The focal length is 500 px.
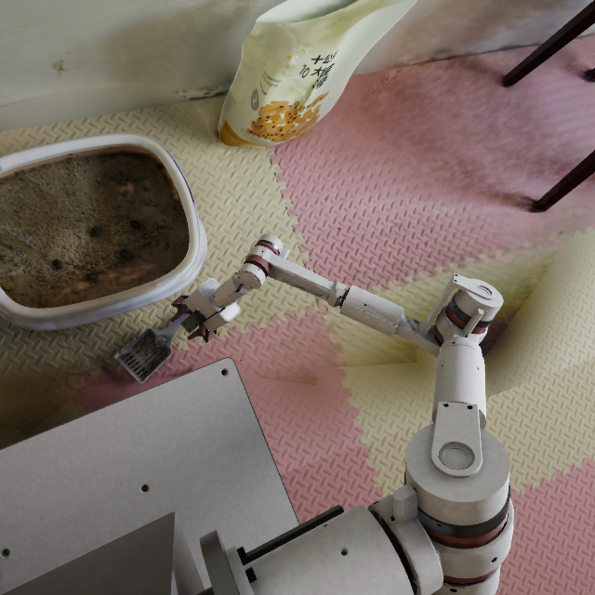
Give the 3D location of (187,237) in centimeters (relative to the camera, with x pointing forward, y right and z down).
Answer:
(117.3, -25.8, -14.1)

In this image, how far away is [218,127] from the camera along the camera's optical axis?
126.1 cm

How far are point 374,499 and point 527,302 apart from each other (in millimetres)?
671

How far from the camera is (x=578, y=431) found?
1.32m

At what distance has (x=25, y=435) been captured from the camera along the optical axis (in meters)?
1.03

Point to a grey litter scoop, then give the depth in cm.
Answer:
(159, 337), 109.3 cm

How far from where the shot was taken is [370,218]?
1308 millimetres

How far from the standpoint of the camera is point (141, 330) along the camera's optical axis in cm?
112.5

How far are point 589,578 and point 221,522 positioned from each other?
1062mm

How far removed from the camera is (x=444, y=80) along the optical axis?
4.752 ft

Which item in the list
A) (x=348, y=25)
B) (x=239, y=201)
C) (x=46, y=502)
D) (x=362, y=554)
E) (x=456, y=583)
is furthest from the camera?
(x=239, y=201)

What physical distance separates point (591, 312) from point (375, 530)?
1263mm

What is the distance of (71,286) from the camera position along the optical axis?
1.10m

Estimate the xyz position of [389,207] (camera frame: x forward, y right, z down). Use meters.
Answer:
(1.327, 0.243, -0.238)

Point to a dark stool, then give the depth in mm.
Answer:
(529, 65), 1402 mm

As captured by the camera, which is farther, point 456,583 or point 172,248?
point 172,248

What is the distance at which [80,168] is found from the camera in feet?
3.70

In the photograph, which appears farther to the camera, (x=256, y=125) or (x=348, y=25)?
(x=256, y=125)

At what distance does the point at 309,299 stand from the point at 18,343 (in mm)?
650
